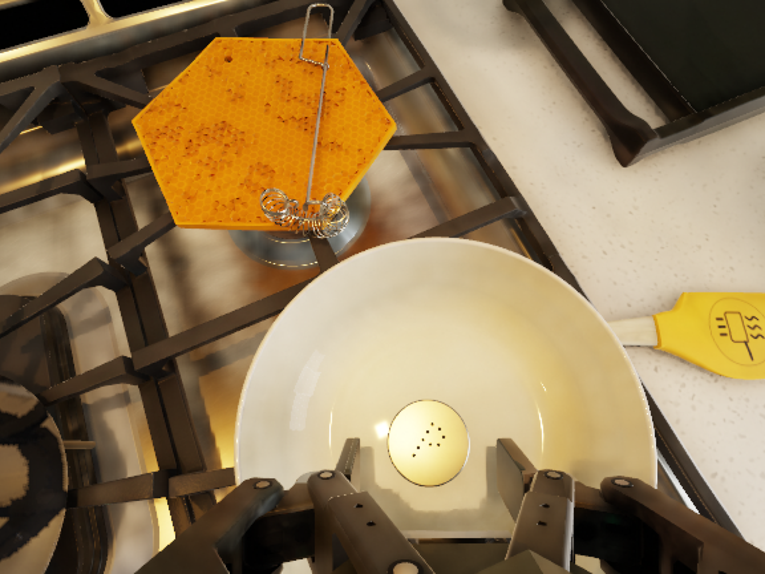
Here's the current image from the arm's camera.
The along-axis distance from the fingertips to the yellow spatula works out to 0.11 m.
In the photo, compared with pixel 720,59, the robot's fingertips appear lower.
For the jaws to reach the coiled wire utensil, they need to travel 0.05 m to the left, 0.12 m up and 0.07 m forward.
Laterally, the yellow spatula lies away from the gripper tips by 0.21 m to the right.
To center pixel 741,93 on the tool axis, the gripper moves 0.28 m to the right and 0.24 m up.
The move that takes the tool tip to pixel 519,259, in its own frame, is 0.05 m to the right, 0.09 m up and 0.02 m forward.
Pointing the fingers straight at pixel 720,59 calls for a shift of 0.27 m to the right and 0.28 m up.
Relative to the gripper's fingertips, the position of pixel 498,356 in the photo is higher.
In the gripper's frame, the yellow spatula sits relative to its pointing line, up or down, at 0.04 m up.
